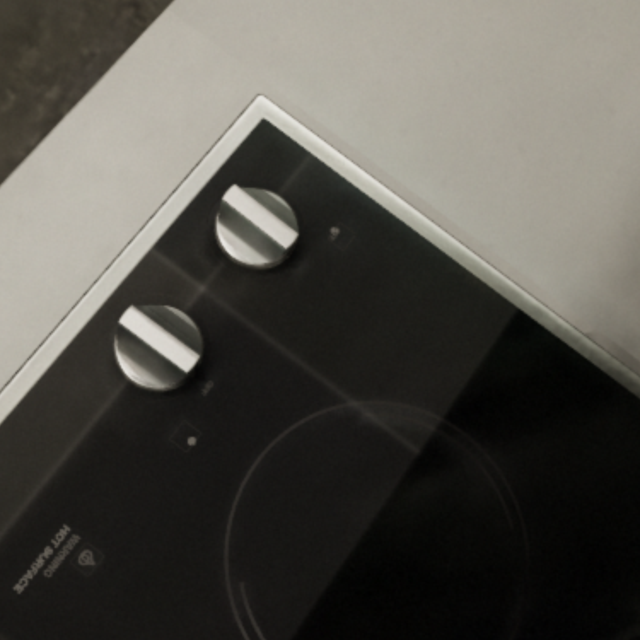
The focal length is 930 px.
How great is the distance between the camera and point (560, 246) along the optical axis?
49.2 centimetres

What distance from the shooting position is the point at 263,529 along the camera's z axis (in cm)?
42.0

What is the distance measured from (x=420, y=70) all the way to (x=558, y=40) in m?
0.084

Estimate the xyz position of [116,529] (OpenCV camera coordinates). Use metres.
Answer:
(-0.091, 0.094, 0.409)

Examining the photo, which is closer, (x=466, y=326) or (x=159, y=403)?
(x=159, y=403)

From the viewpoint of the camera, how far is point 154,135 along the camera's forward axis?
467 mm

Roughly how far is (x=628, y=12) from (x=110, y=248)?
0.324 metres

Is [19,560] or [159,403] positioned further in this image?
[159,403]

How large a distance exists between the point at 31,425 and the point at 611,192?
1.060ft

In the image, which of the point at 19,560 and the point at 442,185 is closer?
the point at 19,560

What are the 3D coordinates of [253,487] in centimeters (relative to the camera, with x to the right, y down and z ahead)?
(-3.1, 7.7, 42.4)

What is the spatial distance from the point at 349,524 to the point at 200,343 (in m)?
0.108

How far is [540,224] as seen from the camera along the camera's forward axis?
0.493 m

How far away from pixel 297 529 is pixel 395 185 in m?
0.183

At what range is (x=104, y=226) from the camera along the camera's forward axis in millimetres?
450

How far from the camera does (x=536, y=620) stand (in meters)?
0.432

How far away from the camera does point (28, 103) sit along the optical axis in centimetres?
138.0

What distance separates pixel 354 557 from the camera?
42.4 cm

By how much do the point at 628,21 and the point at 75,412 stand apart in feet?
1.232

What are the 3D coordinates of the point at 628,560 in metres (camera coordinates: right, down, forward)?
(0.147, 0.115, 0.448)

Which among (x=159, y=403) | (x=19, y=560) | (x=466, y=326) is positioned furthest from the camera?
(x=466, y=326)

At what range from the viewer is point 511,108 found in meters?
0.508

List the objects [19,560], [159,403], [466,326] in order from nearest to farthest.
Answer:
[19,560] → [159,403] → [466,326]
